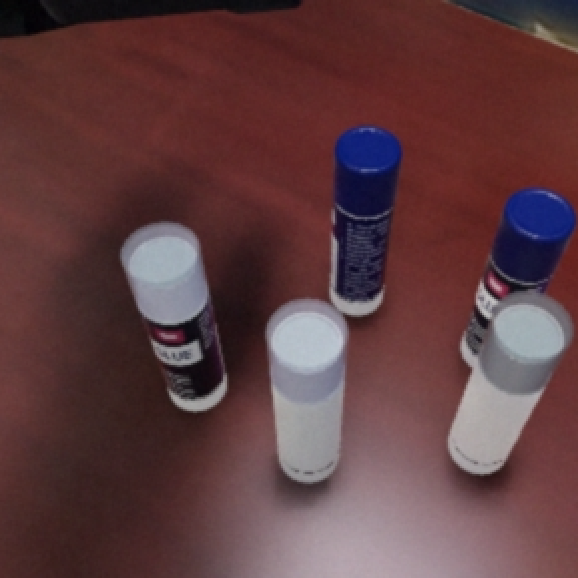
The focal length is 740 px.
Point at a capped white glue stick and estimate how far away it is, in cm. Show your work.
Position in the image: (486, 410)
Opposite edges: (457, 408), (517, 435)
Size in pixels = √((517 - 457)² + (435 - 408)²) = 66 px
Actual size ≈ 2.4 cm
Depth = focal length · actual size / size in pixels = 740 · 2.4 / 66 = 26.9 cm
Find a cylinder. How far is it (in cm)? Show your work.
Position in the image: (306, 338)
Opposite edges: (308, 299), (308, 404)
Size in pixels = 404 - 299 = 105 px
Actual size ≈ 3.4 cm
Depth = focal length · actual size / size in pixels = 740 · 3.4 / 105 = 24.0 cm
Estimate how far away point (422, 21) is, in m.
0.469
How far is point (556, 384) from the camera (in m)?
0.321
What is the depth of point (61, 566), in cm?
27.3
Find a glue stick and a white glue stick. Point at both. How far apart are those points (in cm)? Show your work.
Glue stick: at (201, 374), depth ≈ 28.5 cm
White glue stick: at (310, 436), depth ≈ 25.6 cm
Gap in the image plane ≈ 4.7 cm
Depth gap = 28.5 - 25.6 = 2.9 cm
Straight-line distance = √(gap in the image plane² + depth gap²) = √(4.7² + 2.9²) = 5.5 cm
